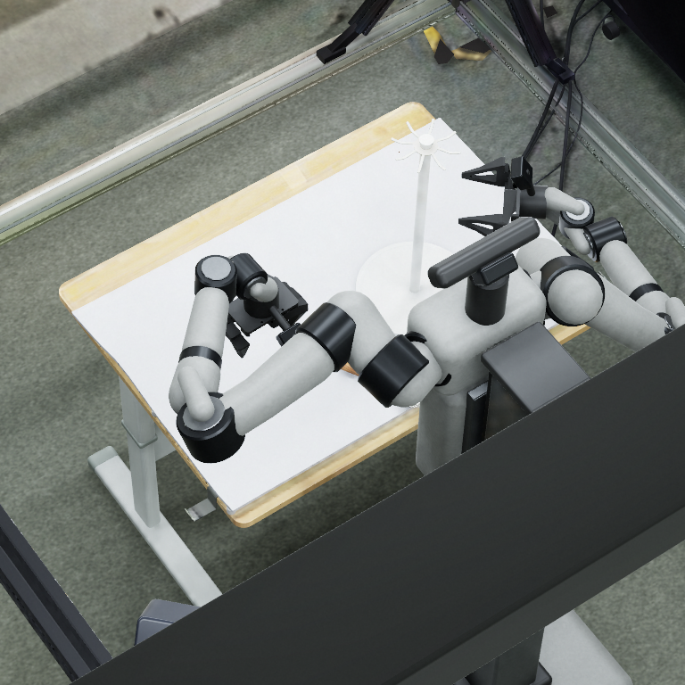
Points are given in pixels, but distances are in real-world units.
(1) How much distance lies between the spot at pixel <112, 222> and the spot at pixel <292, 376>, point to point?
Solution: 5.8 feet
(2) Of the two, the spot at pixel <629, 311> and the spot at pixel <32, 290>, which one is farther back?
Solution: the spot at pixel <32, 290>
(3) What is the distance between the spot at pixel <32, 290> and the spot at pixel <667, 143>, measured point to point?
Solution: 4.6 feet
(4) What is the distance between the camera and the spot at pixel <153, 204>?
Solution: 17.6 feet
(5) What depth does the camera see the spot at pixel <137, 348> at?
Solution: 14.5 feet
